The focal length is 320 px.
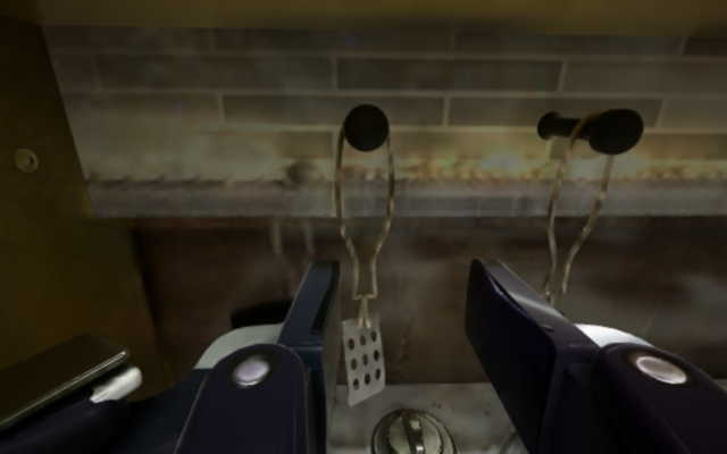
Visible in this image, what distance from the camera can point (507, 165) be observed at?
0.170 m

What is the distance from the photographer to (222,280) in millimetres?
215

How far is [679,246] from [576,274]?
70 millimetres

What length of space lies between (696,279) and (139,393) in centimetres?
38.9

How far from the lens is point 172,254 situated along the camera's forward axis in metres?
0.208

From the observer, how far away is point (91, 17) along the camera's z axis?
0.130 metres

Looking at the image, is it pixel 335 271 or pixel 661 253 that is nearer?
pixel 335 271

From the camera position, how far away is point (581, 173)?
173mm

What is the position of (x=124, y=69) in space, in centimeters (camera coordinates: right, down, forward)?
(-11.2, -7.4, 14.9)

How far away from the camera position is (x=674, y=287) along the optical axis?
0.746 ft

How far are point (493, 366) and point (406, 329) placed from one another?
0.172m

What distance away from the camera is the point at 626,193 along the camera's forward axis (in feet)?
0.582

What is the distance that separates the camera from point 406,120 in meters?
0.161

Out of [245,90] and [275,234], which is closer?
[245,90]

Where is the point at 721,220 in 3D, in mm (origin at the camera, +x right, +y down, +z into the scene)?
(237, -4, 211)

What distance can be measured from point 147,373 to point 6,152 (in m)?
0.157

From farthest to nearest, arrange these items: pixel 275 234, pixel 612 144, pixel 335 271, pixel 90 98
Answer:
pixel 275 234
pixel 90 98
pixel 612 144
pixel 335 271
